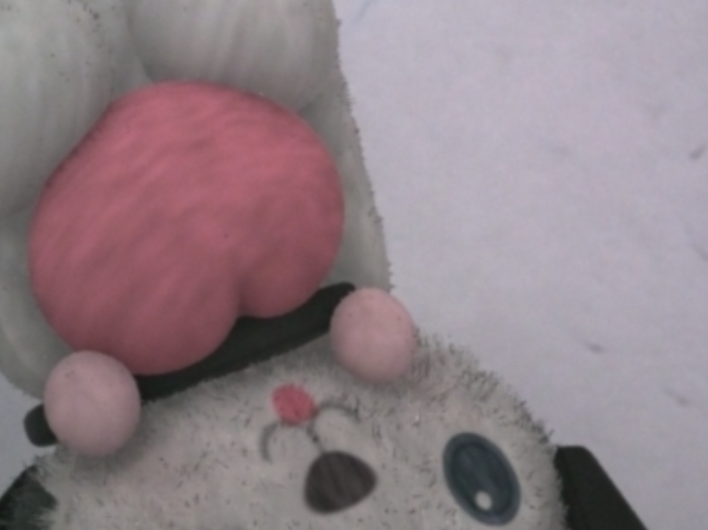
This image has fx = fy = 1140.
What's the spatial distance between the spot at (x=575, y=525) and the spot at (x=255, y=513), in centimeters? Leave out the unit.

3.2

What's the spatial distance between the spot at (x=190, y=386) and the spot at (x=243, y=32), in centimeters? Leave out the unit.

3.4

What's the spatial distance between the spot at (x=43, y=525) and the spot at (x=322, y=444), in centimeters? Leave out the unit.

2.6

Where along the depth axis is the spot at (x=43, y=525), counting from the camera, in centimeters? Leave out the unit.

10.4

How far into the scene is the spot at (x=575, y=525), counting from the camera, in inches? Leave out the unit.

4.3

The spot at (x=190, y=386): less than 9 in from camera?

Yes

